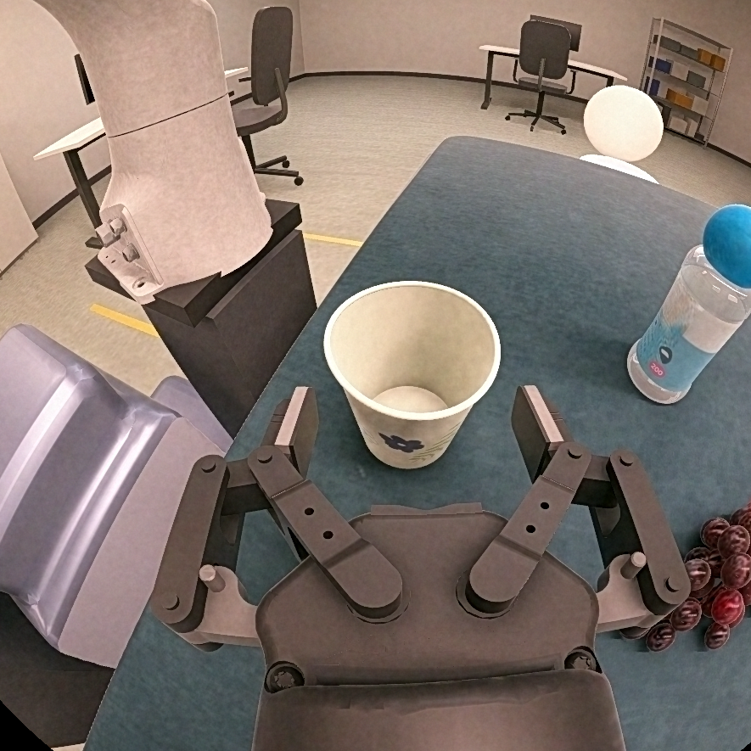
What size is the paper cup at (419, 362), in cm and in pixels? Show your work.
Physical size ≈ 8.0 cm
Endpoints: (382, 284), (454, 435)
Apparent size = √((454 - 382)² + (435 - 284)²) = 167 px
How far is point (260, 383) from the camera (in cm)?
37.9
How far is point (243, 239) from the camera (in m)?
0.296
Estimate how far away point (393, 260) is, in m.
0.328
